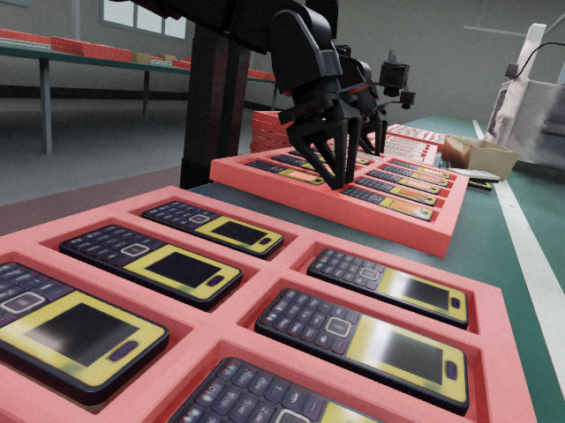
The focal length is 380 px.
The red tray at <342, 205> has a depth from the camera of 44.8 centimeters.
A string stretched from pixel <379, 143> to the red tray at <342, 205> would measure 37.6 centimeters.
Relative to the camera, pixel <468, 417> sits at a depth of 18.8 centimeters.
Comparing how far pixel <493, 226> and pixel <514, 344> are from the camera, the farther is pixel <493, 226>.
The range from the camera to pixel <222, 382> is 16.7 centimeters.
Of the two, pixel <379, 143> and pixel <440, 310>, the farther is pixel <379, 143>.
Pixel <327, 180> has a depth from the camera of 44.4 centimeters.
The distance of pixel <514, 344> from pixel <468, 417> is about 6.6 centimeters.
